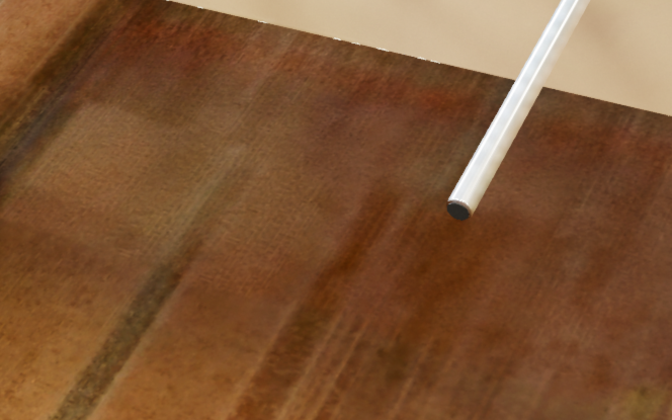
the rod at (x=460, y=199) z distance from camera: 79 cm
depth at the point at (x=649, y=282): 177 cm
the point at (x=65, y=27) observed depth: 225 cm
distance camera to the point at (x=524, y=348): 173 cm
the point at (x=581, y=142) depth: 195 cm
depth of the point at (x=149, y=98): 211 cm
depth to the point at (x=223, y=103): 208 cm
